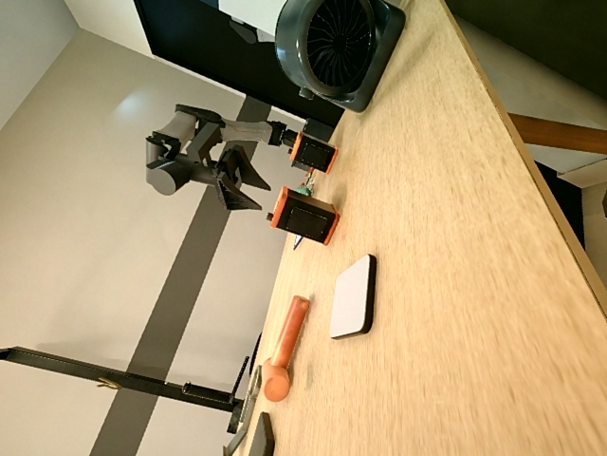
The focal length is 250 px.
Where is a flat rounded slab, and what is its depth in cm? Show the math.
Location: (357, 284)
Edges: (349, 338), (359, 260)
Apparent size = √((359 − 349)² + (338 − 260)²) = 79 px
Real size ≈ 6.9 cm
Distance = focal length × real size ÷ apparent size = 250 × 6.9 ÷ 79 = 21.8 cm
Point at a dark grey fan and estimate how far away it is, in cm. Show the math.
Location: (337, 57)
Edges: (275, 28), (388, 62)
Apparent size = √((388 − 275)² + (62 − 28)²) = 118 px
Real size ≈ 18.8 cm
Distance = focal length × real size ÷ apparent size = 250 × 18.8 ÷ 118 = 39.8 cm
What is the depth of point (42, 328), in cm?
155.7
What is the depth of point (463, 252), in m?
0.138
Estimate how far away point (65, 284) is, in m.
1.637
